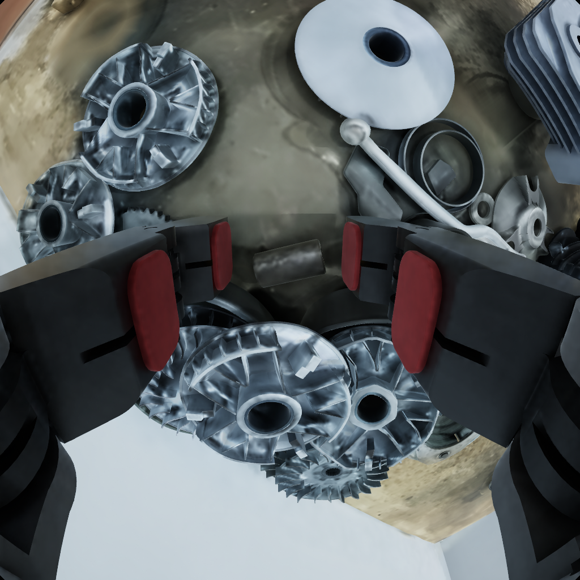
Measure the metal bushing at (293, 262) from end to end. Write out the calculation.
Real span ≈ 4.5 cm
Endpoints: (254, 271), (322, 256)
Span in pixels = √((322 − 254)² + (271 − 256)²) = 70 px
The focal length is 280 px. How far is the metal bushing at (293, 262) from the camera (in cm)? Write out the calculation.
Distance = focal length × real span / span in pixels = 280 × 4.5 / 70 = 18.0 cm
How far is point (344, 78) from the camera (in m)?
0.129
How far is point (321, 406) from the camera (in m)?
0.154
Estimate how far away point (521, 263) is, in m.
0.055
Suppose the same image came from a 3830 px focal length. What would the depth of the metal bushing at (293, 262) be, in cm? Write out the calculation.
Distance = focal length × real span / span in pixels = 3830 × 4.5 / 70 = 246.2 cm
